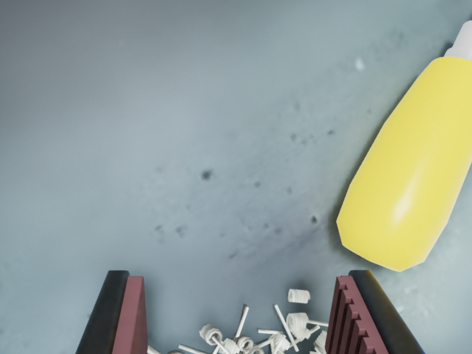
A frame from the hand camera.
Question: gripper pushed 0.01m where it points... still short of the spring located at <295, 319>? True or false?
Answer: True

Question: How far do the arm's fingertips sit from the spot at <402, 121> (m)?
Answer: 0.066m

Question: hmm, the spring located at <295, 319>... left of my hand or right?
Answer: Right

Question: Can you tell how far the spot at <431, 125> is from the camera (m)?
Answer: 0.116m

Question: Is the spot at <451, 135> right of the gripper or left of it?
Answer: Right

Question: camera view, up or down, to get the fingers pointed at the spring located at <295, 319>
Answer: Down

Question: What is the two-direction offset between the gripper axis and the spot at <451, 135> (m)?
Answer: Right: 0.055m and up: 0.026m

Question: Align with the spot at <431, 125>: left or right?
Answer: Right

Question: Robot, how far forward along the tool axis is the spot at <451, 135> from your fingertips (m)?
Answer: 0.033m

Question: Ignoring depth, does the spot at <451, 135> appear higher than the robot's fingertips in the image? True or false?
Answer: True

